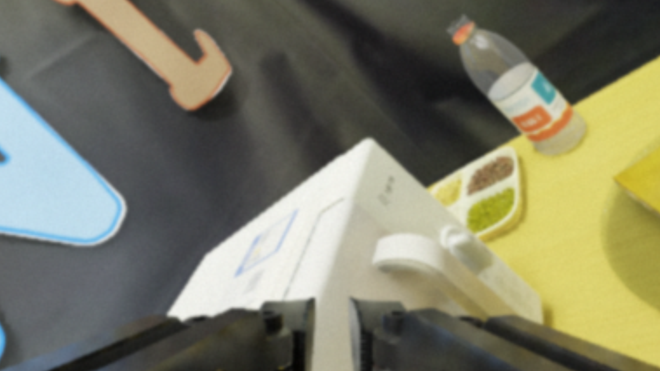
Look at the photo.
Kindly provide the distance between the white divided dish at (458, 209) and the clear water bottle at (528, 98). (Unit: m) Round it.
approximately 0.19 m
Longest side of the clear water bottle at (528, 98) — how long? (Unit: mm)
approximately 221 mm
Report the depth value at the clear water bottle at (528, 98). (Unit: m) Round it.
approximately 0.51 m
